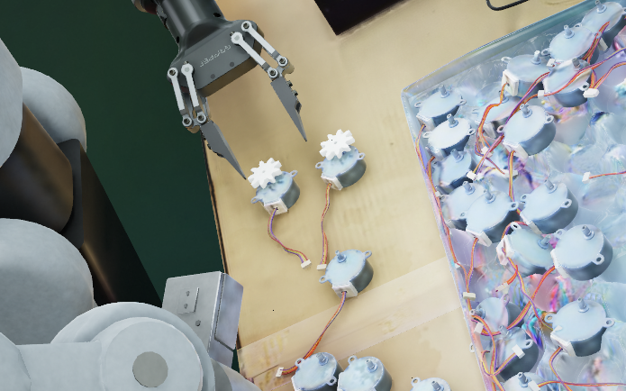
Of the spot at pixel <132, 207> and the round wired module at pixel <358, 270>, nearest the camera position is the round wired module at pixel <358, 270>.
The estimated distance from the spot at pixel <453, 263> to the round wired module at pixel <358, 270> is 0.5 feet.
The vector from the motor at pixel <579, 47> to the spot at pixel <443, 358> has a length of 0.9 feet.
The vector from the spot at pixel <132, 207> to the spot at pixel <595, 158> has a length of 5.8 feet.
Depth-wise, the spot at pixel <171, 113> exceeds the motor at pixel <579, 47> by 5.9 feet.
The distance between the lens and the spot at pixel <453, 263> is 3.9 feet.
